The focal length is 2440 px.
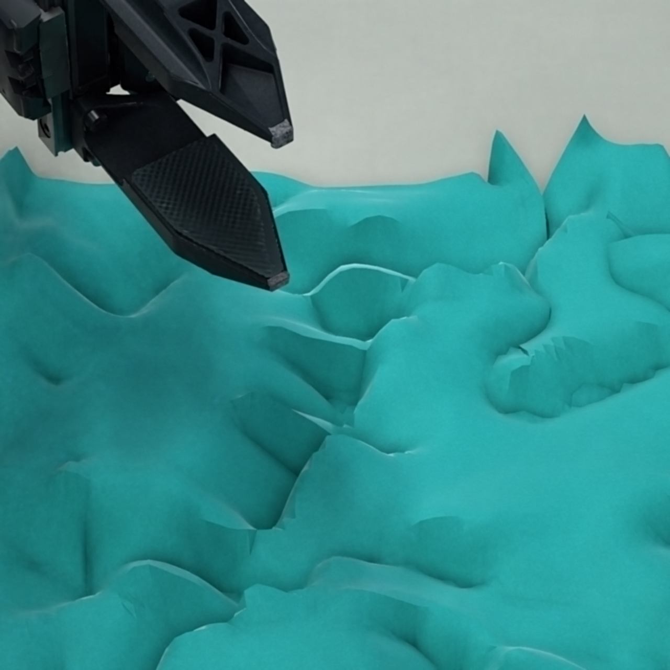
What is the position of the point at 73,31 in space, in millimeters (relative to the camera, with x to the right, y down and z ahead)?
(-67, -78, 628)

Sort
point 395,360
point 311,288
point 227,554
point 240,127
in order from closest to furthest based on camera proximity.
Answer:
1. point 240,127
2. point 227,554
3. point 395,360
4. point 311,288

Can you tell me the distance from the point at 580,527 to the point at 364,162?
208 mm

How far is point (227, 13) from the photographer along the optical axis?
0.585 metres

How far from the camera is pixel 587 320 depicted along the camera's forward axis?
2.502 feet

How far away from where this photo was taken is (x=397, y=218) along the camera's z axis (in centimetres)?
79.3

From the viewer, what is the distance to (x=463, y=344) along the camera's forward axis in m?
0.752

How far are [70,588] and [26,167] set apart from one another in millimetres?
198

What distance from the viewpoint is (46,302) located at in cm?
75.5

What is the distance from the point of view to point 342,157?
2.804ft

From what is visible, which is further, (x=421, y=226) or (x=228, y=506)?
(x=421, y=226)

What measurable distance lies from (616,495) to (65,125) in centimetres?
18.9

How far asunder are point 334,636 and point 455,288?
162mm

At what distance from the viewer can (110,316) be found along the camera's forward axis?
29.94 inches

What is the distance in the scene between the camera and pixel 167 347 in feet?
2.453

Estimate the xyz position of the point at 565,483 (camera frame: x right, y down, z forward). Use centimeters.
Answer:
(6.7, 4.3, 70.5)

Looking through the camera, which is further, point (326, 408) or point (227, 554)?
point (326, 408)

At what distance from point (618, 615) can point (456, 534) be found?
50mm

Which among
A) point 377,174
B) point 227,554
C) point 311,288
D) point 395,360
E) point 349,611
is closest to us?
point 349,611

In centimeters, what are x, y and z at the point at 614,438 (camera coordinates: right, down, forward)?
(8.3, 3.1, 72.8)

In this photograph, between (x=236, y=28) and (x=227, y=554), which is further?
(x=227, y=554)

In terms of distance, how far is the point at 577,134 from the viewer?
82.7 centimetres

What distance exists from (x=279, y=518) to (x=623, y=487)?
10.0 cm
